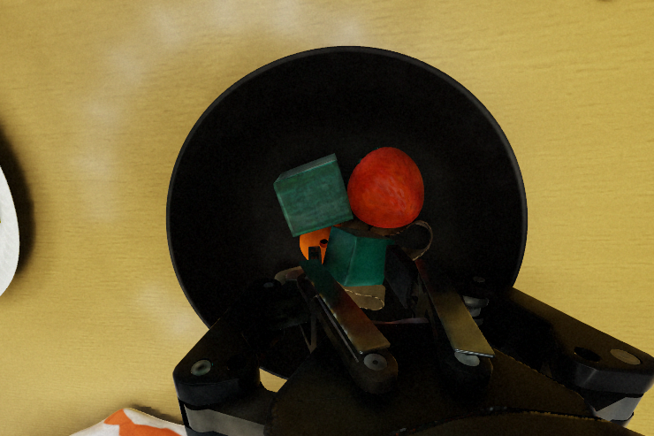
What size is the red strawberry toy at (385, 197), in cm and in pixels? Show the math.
Physical size ~ 4.4 cm
Edge pixels: (385, 146), (385, 227)
Size in pixels = 227 - 146 = 81 px
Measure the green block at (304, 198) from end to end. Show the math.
Physical size ~ 3.9 cm
Edge pixels: (281, 207), (345, 185)
Size in pixels = sqrt((345 - 281)**2 + (207 - 185)**2) = 68 px
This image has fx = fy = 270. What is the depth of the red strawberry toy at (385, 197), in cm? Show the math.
Distance = focal length * physical size / size in pixels = 270 * 4.4 / 81 = 14.7 cm
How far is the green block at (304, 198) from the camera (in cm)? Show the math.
Distance = focal length * physical size / size in pixels = 270 * 3.9 / 68 = 15.5 cm
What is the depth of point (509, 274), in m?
0.122
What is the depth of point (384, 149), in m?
0.145
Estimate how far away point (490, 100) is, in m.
0.158
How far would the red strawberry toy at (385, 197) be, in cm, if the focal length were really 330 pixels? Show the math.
Distance = focal length * physical size / size in pixels = 330 * 4.4 / 81 = 17.9 cm
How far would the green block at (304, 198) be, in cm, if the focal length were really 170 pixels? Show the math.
Distance = focal length * physical size / size in pixels = 170 * 3.9 / 68 = 9.8 cm
